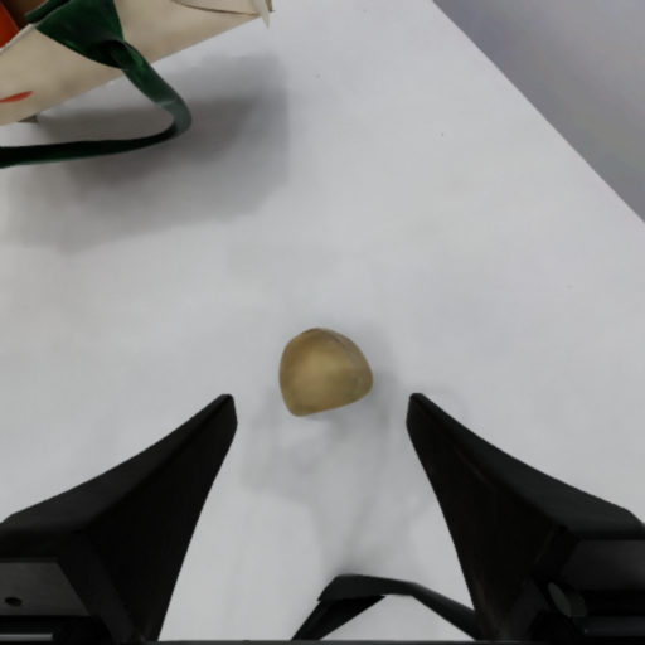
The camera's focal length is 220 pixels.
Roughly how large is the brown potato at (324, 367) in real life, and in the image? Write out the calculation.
Real size ≈ 5.4 cm
Edges: (278, 379), (365, 358)
Size in pixels = sqrt((365 - 278)^2 + (379 - 358)^2) = 89 px
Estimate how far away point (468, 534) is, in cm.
6.9
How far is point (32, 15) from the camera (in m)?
0.09
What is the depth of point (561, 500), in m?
0.05
